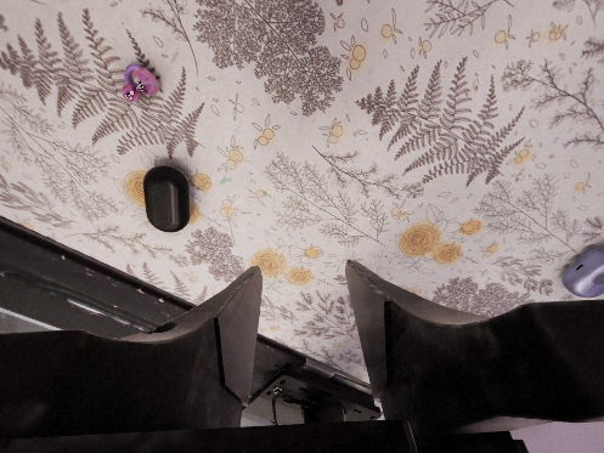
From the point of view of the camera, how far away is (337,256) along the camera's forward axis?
31.3 cm

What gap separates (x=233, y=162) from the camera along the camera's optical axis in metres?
0.25

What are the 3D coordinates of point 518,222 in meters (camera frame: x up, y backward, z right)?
(0.004, -0.295, 0.234)

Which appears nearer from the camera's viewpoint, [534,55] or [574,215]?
[534,55]

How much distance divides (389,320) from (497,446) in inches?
1.47

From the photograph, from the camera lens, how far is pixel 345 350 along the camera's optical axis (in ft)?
1.32

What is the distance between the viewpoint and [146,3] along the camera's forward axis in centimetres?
19.3

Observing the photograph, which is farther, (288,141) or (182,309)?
(182,309)

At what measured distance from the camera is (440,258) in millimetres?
318

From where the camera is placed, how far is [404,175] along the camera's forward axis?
0.27 meters

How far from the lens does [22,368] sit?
1.30 inches

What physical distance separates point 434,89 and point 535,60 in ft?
0.26

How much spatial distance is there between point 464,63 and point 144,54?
0.831 ft

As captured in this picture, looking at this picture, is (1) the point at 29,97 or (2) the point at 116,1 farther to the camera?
(1) the point at 29,97

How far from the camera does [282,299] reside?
34.6 centimetres

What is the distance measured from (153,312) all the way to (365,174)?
12.34 inches

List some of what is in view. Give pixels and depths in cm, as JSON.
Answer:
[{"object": "black charging case", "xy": [162, 202], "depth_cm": 24.7}, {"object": "purple charging case", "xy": [594, 271], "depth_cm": 30.0}]

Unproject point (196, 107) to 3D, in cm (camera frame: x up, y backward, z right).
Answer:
(10.1, -22.9, -9.0)
